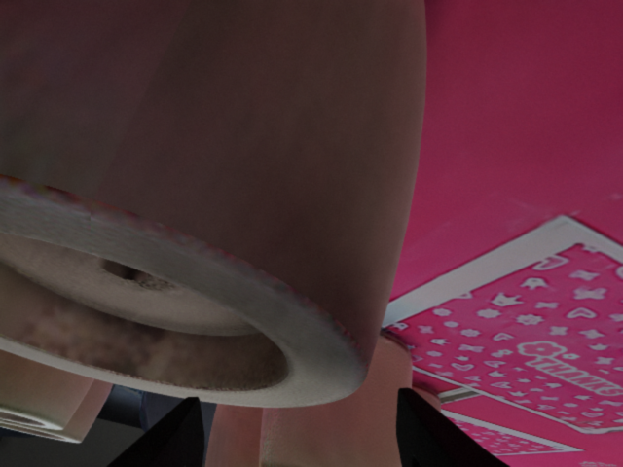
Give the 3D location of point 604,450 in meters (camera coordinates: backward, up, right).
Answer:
(-0.659, -0.326, 0.440)

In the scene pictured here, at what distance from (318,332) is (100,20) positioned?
60 mm

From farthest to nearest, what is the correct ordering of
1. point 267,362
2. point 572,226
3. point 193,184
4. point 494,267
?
point 494,267, point 572,226, point 267,362, point 193,184

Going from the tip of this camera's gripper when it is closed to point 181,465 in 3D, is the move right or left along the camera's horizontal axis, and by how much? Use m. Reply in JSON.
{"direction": "left", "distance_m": 0.023}

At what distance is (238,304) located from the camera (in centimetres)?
7.3

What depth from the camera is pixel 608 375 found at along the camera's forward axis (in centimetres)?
41.4

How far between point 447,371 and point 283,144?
1.543 ft

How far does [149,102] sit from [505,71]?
0.518ft

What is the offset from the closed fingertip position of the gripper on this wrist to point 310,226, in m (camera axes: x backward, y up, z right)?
(0.034, 0.044, 0.002)

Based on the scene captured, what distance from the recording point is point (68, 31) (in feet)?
0.209

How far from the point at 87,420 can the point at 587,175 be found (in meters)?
0.568

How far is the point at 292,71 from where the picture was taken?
0.075m

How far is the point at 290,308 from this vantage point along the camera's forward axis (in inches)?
2.80

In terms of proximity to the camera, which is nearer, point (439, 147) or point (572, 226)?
point (439, 147)

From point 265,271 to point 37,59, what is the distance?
0.043 m

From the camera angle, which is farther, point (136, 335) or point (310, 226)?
point (136, 335)

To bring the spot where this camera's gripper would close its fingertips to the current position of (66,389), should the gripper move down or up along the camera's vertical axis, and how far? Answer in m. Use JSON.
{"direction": "down", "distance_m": 0.099}

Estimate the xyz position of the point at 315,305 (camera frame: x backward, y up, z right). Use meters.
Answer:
(-0.071, -0.012, 0.001)

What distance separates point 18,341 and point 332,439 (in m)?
0.285

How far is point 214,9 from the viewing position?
0.235ft

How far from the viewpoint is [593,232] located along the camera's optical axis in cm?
24.7

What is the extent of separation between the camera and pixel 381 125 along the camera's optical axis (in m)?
0.090

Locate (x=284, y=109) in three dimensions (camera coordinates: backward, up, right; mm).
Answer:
(-72, 20, -4)

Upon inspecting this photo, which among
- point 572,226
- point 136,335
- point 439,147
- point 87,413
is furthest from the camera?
point 87,413

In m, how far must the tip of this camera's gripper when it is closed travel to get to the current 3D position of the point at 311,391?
0.010

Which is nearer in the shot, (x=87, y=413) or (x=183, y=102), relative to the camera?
(x=183, y=102)

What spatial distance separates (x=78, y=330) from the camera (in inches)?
5.44
